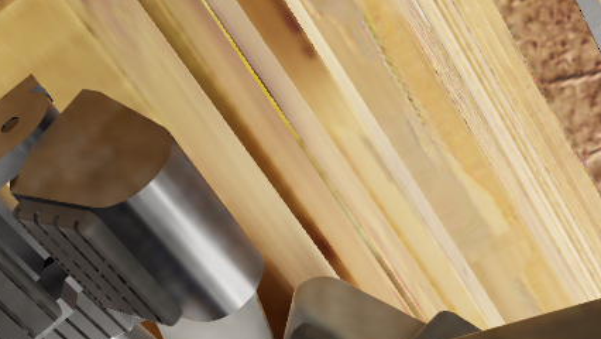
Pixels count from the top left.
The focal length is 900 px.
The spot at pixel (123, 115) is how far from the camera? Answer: It's roughly 109 millimeters from the lens.
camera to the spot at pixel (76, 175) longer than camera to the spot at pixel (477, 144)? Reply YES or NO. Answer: NO
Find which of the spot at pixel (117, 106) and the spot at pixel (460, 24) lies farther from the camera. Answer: I'd go with the spot at pixel (460, 24).
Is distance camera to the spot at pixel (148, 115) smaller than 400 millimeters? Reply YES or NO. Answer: YES
